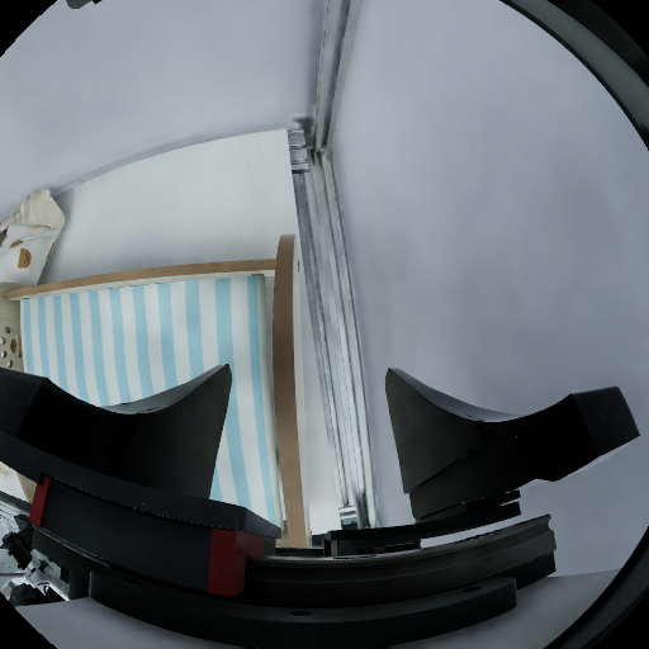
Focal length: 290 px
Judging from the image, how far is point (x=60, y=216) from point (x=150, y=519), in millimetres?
617 millimetres.
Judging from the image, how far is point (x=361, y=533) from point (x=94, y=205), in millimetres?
598 millimetres.
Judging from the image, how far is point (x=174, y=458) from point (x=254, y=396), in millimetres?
236 millimetres.
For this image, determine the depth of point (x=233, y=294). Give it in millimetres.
306 millimetres.
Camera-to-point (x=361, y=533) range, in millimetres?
62 millimetres.
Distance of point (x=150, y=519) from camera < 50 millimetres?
Yes.
